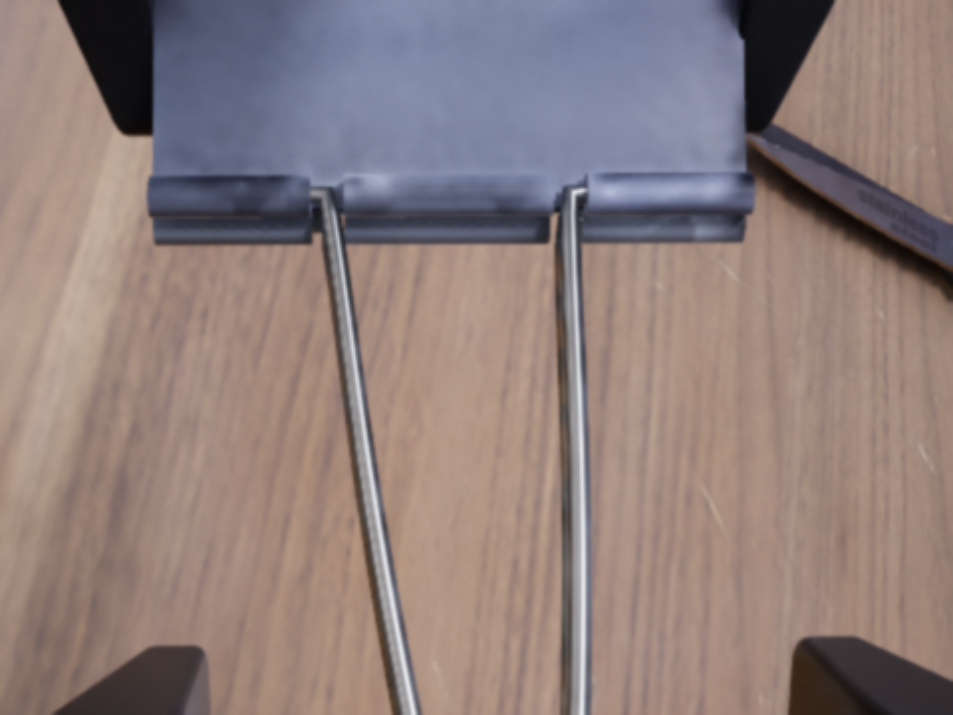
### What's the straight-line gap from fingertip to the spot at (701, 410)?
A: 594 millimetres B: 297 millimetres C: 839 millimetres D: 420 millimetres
B

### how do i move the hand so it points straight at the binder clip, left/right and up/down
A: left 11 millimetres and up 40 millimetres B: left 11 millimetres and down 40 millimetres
A

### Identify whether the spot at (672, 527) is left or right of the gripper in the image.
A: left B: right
B

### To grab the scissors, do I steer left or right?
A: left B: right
B

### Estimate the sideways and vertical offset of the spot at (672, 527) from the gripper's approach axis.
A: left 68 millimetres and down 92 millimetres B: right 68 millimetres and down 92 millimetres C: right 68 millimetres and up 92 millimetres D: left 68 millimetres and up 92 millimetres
B

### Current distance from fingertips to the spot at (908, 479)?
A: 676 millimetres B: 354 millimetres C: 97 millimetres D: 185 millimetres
B

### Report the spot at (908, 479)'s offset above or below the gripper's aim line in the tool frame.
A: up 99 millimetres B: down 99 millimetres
B

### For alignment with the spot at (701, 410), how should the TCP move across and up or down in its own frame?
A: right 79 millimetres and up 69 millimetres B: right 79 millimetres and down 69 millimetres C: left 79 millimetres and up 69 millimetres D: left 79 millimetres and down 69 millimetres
B

